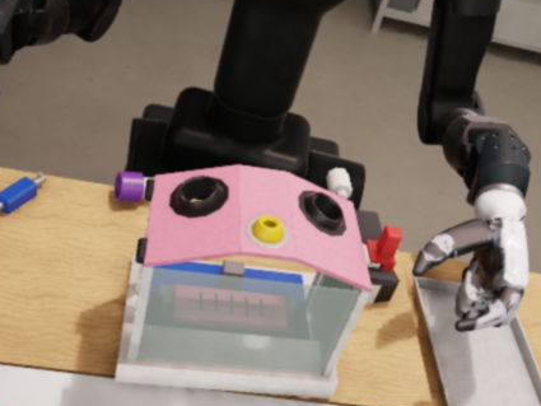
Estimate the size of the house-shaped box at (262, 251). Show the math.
Physical size: about 20.4 cm
Edges: (252, 391), (269, 169)
Size in pixels = sqrt((269 - 252)^2 + (391 - 169)^2) = 223 px
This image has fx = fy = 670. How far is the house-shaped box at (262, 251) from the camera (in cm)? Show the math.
Distance from the camera = focal length * physical size / size in pixels = 670 * 20.4 / 223 = 61.3 cm
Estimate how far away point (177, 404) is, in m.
0.591
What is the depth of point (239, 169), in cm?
58.3
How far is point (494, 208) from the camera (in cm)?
71.6
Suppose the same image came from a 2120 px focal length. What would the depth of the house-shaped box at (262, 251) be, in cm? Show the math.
Distance from the camera = focal length * physical size / size in pixels = 2120 * 20.4 / 223 = 193.9 cm
